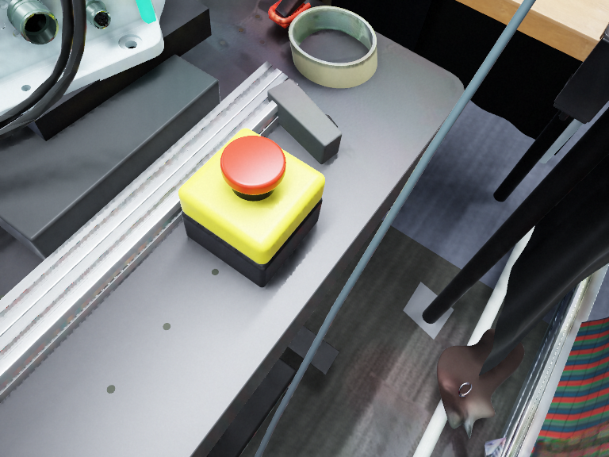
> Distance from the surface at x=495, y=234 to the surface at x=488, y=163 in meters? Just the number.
0.72
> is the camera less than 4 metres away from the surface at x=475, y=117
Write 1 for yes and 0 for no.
1
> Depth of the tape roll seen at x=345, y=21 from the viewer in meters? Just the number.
0.47
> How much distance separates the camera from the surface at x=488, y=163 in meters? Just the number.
1.51
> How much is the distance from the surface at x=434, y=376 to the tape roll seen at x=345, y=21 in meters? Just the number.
0.94
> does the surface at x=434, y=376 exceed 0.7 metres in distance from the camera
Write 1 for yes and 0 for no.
1
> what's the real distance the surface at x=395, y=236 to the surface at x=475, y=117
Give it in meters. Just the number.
0.57
